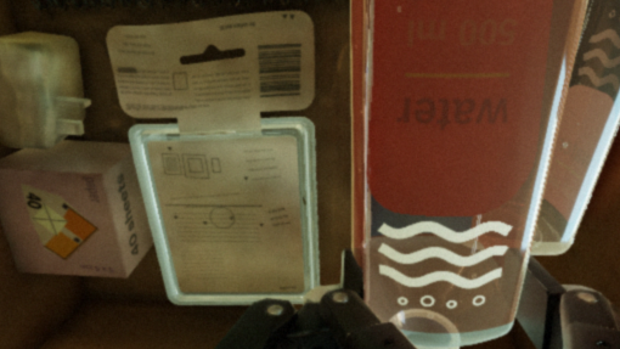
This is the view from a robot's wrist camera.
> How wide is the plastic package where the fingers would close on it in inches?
~3.9 inches.
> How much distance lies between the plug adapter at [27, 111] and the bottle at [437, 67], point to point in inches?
~7.4 inches.
